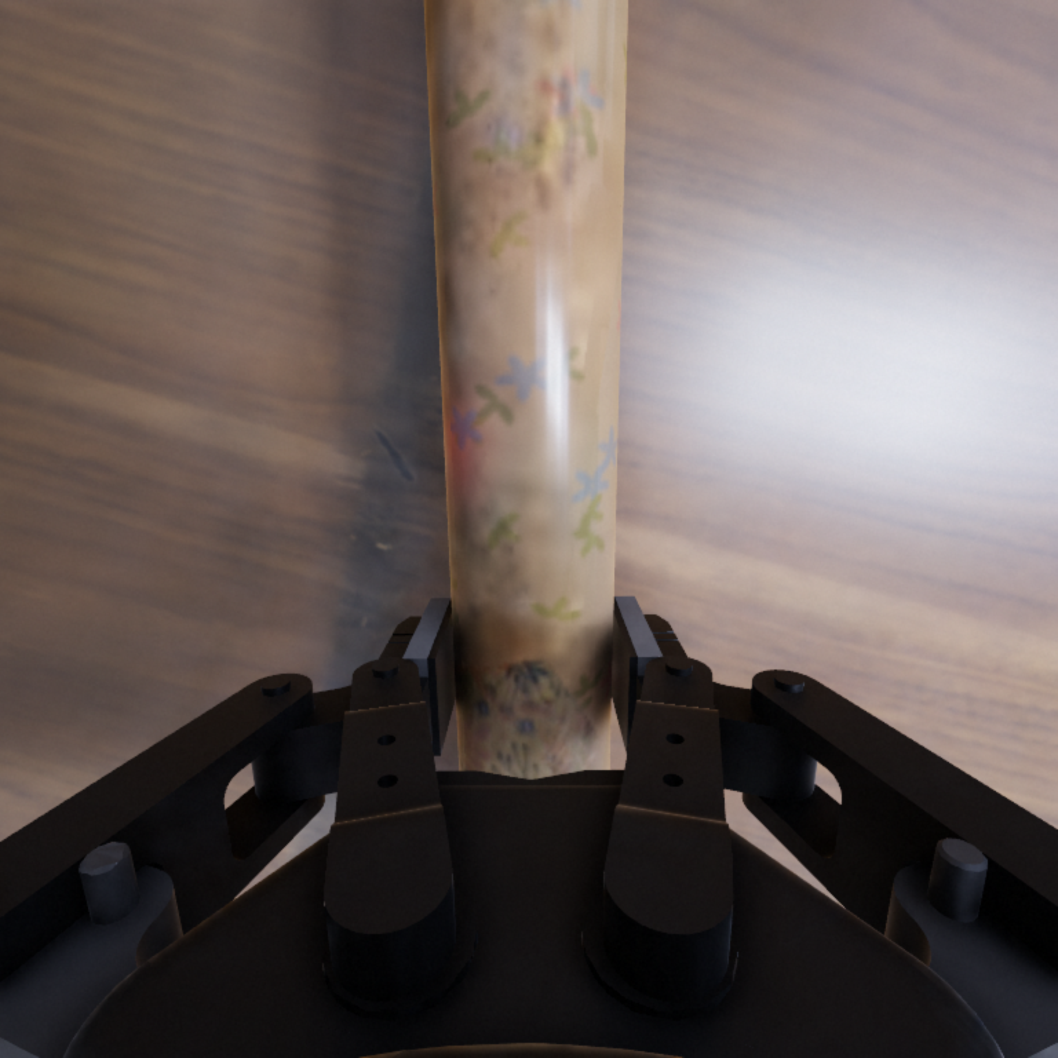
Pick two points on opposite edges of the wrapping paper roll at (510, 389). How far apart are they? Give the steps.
Actual size ≈ 3.6 cm
Opposite edges: (442, 389), (618, 389)
Size in pixels = 618 - 442 = 176 px
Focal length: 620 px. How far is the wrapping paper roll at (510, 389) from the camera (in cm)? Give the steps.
Depth = focal length · actual size / size in pixels = 620 · 3.6 / 176 = 12.7 cm
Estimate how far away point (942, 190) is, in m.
0.17
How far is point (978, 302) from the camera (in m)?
0.18
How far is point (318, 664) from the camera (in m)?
0.20
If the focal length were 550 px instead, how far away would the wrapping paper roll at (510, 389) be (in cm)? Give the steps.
Depth = focal length · actual size / size in pixels = 550 · 3.6 / 176 = 11.2 cm
